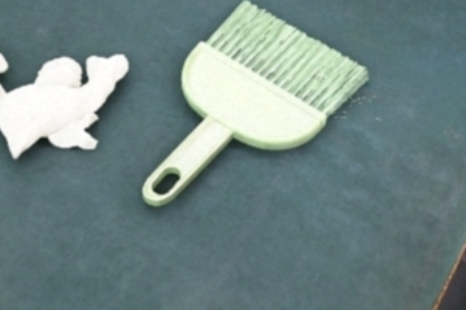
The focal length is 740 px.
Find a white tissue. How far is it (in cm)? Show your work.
Location: (24, 112)
Edge pixels: (1, 132), (125, 58)
Size in pixels = √((125 − 1)² + (132 − 58)²) = 144 px
Actual size ≈ 10.2 cm
Depth = focal length × actual size ÷ size in pixels = 740 × 10.2 ÷ 144 = 52.4 cm
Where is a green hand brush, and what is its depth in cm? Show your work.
Location: (269, 94)
Edge pixels: (183, 67), (272, 150)
Size in pixels = √((272 − 183)² + (150 − 67)²) = 122 px
Actual size ≈ 9.5 cm
Depth = focal length × actual size ÷ size in pixels = 740 × 9.5 ÷ 122 = 57.6 cm
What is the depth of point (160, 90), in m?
0.570
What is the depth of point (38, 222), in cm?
49.6
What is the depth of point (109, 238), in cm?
49.5
